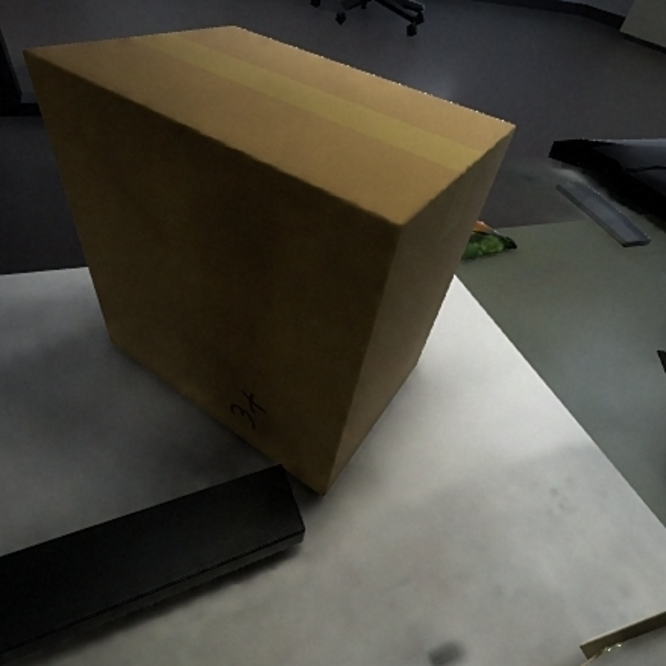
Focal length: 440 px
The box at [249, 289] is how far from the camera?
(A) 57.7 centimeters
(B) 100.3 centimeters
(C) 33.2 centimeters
(C) 33.2 centimeters

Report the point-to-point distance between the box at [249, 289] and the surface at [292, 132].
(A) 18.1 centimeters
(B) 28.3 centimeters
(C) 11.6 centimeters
(C) 11.6 centimeters

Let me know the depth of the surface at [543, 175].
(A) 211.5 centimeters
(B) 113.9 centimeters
(B) 113.9 centimeters

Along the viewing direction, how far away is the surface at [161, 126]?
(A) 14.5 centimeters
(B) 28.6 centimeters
(B) 28.6 centimeters

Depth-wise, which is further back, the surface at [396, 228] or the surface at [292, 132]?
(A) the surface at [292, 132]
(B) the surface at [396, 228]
(A) the surface at [292, 132]

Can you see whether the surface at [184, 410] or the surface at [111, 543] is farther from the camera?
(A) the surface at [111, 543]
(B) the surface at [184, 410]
(B) the surface at [184, 410]

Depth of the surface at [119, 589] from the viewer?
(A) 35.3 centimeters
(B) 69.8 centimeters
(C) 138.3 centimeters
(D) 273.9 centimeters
(A) 35.3 centimeters

